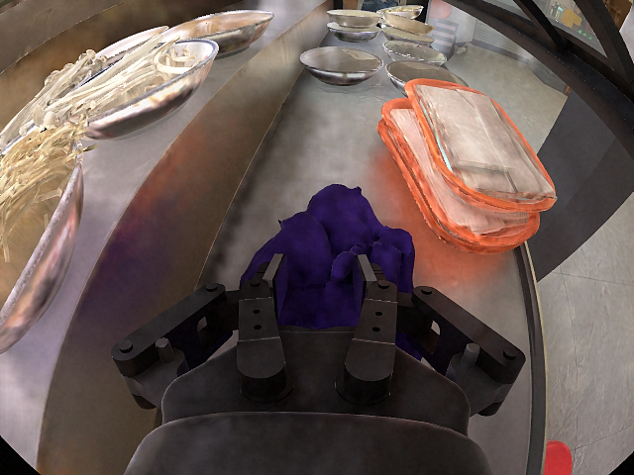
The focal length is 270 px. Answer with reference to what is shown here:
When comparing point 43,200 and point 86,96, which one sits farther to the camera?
point 86,96

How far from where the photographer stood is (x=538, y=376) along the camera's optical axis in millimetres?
148

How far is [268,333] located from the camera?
76mm

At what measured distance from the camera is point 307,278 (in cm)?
16.9

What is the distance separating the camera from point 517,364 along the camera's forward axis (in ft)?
0.198

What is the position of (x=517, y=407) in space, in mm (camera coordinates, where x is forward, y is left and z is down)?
(139, -152, 129)

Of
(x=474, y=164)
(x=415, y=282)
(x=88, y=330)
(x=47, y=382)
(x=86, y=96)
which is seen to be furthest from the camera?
(x=415, y=282)

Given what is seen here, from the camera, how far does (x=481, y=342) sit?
0.240 ft

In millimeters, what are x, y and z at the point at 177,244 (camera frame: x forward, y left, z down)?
(171, 96, 5)

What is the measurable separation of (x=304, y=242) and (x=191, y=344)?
0.099 metres

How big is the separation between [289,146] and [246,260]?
14.8 centimetres

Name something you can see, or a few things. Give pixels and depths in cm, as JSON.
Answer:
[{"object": "loose white mushrooms", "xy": [115, 85], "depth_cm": 12.6}, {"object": "food display counter", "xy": [514, 15], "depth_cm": 14.6}]

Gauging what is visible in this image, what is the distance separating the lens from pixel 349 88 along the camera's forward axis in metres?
0.385

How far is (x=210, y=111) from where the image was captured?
7.17 inches

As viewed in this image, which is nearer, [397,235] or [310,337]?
[310,337]

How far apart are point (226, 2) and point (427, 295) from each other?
831mm

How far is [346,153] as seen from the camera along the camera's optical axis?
288mm

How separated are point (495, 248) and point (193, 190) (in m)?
0.238
